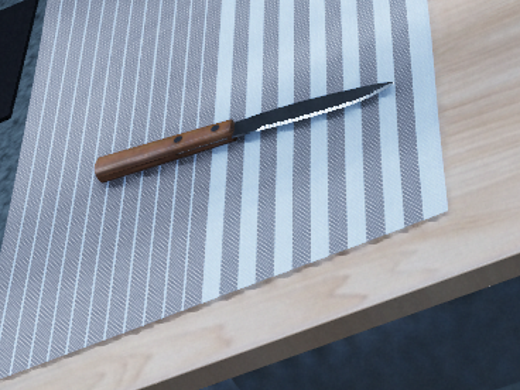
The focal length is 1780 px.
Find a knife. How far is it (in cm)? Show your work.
Pixel: (191, 146)
Edges: (94, 172), (383, 82)
Size in the image = √((383 - 94)² + (172 - 82)²) = 303 px
Actual size ≈ 19.5 cm
Depth = focal length × actual size / size in the image = 1780 × 19.5 / 303 = 114.6 cm
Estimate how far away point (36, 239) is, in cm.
112.1
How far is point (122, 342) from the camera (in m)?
1.004
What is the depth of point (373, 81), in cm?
107.5
